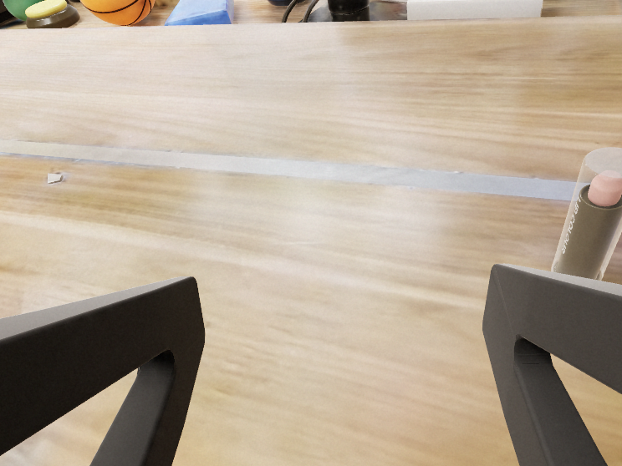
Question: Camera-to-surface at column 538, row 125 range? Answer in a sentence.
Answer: It's about 0.291 metres away.

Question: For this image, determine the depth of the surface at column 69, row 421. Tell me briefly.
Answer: Depth: 0.204 metres.

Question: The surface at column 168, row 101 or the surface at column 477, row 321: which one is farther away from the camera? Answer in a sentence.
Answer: My answer is the surface at column 168, row 101.

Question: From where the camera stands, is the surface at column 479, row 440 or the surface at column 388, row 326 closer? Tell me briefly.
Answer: The surface at column 479, row 440, I think.

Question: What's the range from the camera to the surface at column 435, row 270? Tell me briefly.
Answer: 0.221 metres.

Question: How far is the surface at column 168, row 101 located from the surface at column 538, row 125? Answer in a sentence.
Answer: I get 0.321 metres.

